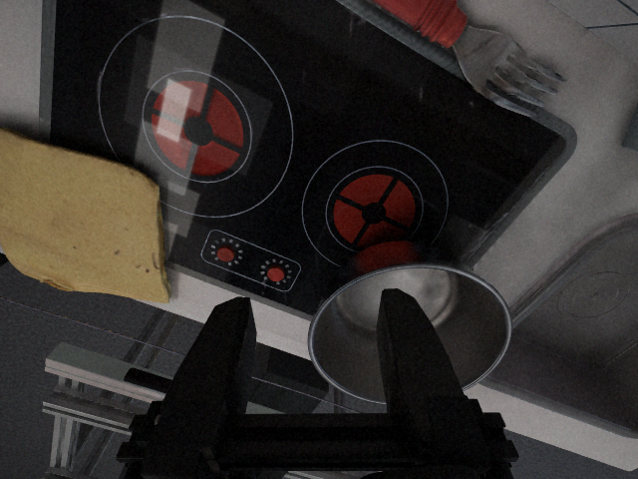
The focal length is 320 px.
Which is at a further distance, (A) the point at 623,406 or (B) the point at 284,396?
(B) the point at 284,396

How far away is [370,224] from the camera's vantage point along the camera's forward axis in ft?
0.683

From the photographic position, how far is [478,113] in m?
0.173

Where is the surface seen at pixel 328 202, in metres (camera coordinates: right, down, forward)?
(0.006, -0.023, 0.201)

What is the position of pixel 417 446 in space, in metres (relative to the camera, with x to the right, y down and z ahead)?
(0.024, 0.051, 0.079)

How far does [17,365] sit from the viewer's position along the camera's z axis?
130.9 cm

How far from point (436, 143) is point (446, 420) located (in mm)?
146

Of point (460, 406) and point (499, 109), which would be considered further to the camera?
point (499, 109)

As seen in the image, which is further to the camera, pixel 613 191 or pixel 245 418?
pixel 613 191

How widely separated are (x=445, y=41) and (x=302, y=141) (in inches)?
3.29

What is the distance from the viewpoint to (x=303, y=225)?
210 millimetres

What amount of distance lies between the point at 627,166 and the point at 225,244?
24.9 centimetres

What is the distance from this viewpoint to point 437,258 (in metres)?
0.175

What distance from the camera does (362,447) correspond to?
0.266ft

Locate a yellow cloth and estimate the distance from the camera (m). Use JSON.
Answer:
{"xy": [49, 199], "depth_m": 0.194}

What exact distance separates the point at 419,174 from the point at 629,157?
11.9 centimetres

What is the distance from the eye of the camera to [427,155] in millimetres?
185

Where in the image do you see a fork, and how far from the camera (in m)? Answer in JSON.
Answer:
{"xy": [455, 34], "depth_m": 0.149}

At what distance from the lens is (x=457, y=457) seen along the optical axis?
7.3 cm
